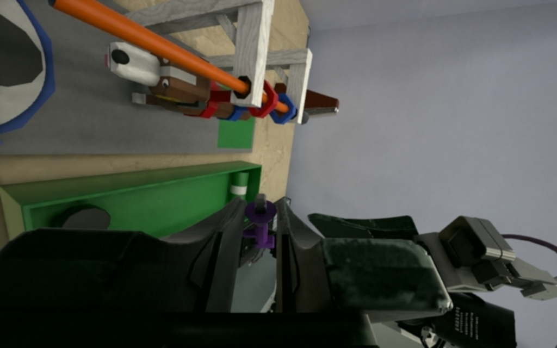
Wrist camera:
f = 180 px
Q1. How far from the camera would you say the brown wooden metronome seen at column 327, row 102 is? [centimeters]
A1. 52.0 centimeters

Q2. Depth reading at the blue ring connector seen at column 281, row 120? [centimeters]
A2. 24.0 centimeters

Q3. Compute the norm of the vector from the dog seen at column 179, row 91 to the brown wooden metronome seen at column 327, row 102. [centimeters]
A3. 45.2 centimeters

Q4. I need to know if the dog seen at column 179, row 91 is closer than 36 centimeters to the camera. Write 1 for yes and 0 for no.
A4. 1

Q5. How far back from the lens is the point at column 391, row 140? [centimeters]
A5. 69.1 centimeters

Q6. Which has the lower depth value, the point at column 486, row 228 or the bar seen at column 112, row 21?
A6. the bar seen at column 112, row 21

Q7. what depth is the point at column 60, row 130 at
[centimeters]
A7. 19.5 centimeters

